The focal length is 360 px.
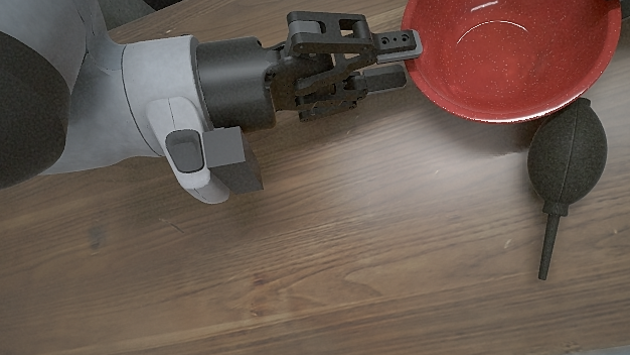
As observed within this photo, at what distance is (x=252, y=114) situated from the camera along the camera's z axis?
28.1 centimetres

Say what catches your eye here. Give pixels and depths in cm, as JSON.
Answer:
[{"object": "black air blower", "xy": [557, 148], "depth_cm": 26.0}]

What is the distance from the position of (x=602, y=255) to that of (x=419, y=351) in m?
0.174

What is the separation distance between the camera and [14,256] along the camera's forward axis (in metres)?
0.493

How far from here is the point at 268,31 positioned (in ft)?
1.385

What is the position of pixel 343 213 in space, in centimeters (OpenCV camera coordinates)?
(3.0, 3.6, 35.9)

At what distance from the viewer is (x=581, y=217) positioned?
290mm

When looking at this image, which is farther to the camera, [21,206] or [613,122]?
[21,206]

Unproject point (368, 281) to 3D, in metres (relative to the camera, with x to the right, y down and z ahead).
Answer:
(0.052, 0.099, 0.340)

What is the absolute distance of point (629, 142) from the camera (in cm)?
28.7

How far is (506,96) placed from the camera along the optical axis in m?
0.319

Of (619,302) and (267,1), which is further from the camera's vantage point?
(267,1)

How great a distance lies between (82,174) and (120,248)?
0.373ft

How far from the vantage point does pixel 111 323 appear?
16.84 inches

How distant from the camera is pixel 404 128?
0.352 metres

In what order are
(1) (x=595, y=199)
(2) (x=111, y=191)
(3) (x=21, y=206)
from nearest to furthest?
(1) (x=595, y=199) → (2) (x=111, y=191) → (3) (x=21, y=206)

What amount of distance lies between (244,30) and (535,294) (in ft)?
1.333

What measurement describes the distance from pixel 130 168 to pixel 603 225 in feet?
1.624
